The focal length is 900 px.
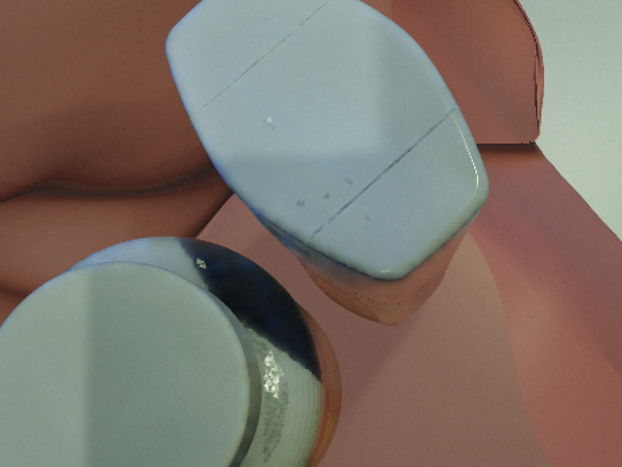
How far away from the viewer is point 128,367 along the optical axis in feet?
0.432

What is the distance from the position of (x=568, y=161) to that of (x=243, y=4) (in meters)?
0.137

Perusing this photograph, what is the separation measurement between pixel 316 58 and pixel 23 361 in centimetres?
6.1

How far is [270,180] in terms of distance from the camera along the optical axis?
114 mm

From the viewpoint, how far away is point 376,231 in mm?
112

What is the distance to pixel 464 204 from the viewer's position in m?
0.111

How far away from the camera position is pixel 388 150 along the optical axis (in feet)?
0.373

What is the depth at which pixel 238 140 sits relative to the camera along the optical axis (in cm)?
11.6

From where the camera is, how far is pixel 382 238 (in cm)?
11.2

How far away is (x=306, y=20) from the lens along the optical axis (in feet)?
0.388

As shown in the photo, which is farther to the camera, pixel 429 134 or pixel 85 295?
pixel 85 295

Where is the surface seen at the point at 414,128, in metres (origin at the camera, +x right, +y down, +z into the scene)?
(0.013, -0.014, 0.114)

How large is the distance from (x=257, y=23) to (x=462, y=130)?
3.1cm

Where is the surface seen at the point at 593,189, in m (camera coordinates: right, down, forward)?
(0.074, -0.012, 0.230)

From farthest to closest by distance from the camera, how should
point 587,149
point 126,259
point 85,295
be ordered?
point 587,149 → point 126,259 → point 85,295

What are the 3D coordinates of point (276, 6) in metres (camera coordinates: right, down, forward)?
(-0.005, -0.030, 0.119)

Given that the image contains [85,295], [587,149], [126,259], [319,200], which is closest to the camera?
[319,200]

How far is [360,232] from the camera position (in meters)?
0.112

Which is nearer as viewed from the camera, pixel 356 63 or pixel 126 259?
pixel 356 63

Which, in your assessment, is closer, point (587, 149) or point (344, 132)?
point (344, 132)

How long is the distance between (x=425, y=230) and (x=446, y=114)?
15 mm

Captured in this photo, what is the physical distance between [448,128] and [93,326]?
0.059 metres

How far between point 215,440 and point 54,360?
26 millimetres
